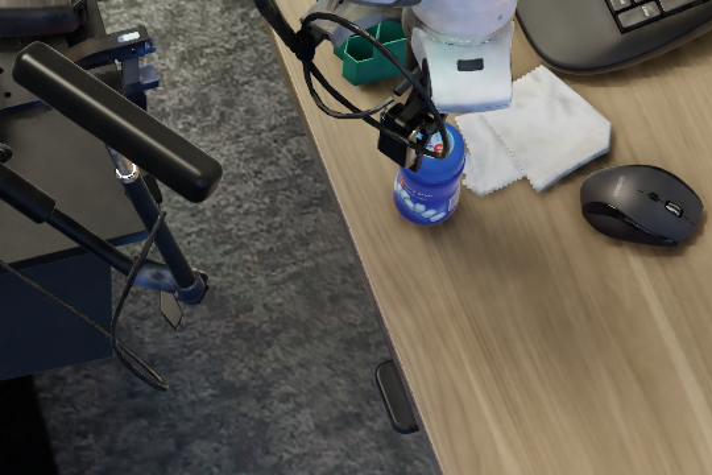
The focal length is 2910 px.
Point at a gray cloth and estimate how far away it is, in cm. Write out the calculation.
Pixel: (549, 120)
Edges: (466, 174), (585, 101)
Apparent size = √((585 − 466)² + (174 − 101)²) = 140 px
Real size ≈ 12.9 cm
Depth = focal length × real size ÷ apparent size = 2910 × 12.9 ÷ 140 = 268.1 cm
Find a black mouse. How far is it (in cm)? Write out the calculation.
Pixel: (661, 215)
Edges: (579, 193), (701, 213)
Apparent size = √((701 − 579)² + (213 − 193)²) = 124 px
Real size ≈ 11.0 cm
Depth = focal length × real size ÷ apparent size = 2910 × 11.0 ÷ 124 = 258.1 cm
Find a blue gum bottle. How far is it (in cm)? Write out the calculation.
Pixel: (443, 194)
Edges: (392, 199), (460, 188)
Apparent size = √((460 − 392)² + (199 − 188)²) = 69 px
Real size ≈ 6.1 cm
Depth = focal length × real size ÷ apparent size = 2910 × 6.1 ÷ 69 = 257.3 cm
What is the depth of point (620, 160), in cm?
260.3
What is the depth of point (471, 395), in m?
2.483
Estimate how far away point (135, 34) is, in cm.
251.8
